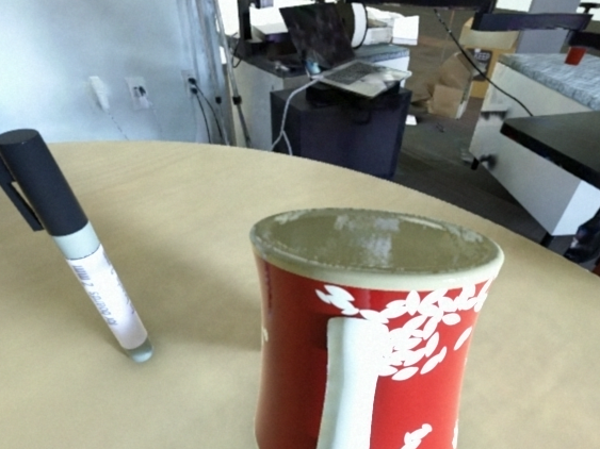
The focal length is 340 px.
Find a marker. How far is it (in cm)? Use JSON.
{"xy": [84, 254], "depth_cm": 14.2}
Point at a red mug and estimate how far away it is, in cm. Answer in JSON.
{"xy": [375, 425], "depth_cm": 10.9}
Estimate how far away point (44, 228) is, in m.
0.132
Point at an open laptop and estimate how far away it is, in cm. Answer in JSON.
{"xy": [305, 30], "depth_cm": 119.9}
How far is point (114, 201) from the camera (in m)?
0.322
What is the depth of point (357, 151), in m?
1.353
